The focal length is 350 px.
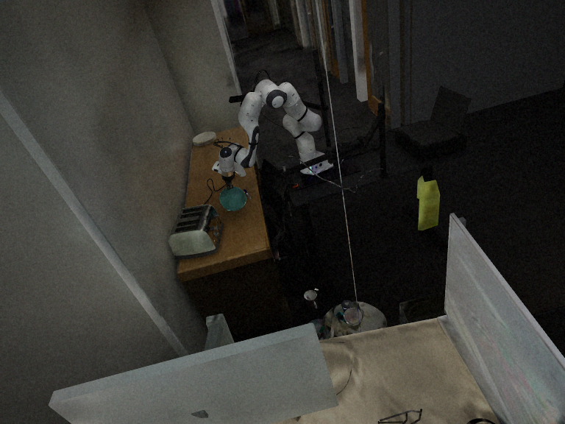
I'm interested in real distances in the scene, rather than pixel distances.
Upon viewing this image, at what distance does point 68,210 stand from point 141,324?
25.75 inches

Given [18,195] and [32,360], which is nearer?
[18,195]

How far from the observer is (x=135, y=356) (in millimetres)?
1702

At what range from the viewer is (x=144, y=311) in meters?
1.533

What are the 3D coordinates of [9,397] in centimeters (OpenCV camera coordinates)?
(-136.2, 92.5, 172.5)

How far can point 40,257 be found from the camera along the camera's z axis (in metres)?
1.281

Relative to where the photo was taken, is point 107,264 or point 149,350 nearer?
point 107,264

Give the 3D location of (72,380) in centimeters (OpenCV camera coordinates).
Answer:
(-105.4, 84.7, 173.1)

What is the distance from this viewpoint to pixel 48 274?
4.366 feet

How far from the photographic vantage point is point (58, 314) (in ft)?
4.789

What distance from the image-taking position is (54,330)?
150.8 centimetres

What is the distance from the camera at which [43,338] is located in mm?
1528

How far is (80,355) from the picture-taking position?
163.3 centimetres

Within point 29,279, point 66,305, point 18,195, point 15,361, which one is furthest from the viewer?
point 15,361

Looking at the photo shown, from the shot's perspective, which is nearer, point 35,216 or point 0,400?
point 35,216

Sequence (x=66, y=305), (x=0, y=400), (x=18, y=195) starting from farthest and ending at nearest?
(x=0, y=400)
(x=66, y=305)
(x=18, y=195)

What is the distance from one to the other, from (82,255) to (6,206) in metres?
0.290

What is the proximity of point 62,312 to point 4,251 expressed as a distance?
36.2cm

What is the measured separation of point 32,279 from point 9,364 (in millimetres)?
588

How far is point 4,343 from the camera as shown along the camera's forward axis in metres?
1.505

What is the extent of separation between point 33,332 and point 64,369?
0.990 ft

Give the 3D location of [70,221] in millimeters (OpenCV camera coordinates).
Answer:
(-748, 35, 1217)

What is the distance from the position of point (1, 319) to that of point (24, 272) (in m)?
0.300
